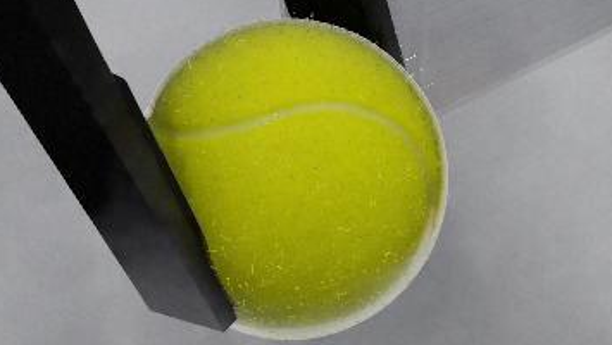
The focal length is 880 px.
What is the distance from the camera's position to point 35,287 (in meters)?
0.290

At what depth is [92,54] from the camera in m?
0.141

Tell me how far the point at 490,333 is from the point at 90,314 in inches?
4.96

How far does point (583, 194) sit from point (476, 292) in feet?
0.201

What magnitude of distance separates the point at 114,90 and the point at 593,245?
0.650 feet

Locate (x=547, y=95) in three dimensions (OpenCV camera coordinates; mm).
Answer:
(96, -31, 352)

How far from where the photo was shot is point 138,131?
149 mm

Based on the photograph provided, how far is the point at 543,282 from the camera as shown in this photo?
281 mm

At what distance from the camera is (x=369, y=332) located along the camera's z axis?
0.270m

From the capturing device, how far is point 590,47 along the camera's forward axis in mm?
374

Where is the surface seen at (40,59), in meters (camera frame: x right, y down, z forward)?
(-0.042, -0.018, 0.141)

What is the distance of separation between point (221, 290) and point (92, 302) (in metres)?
0.131

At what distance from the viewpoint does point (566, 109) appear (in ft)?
1.131

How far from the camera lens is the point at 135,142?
5.84 inches

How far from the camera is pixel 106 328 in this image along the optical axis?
276mm

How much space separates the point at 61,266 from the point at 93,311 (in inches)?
0.96

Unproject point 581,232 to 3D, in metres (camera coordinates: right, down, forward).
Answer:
(0.094, 0.020, 0.297)
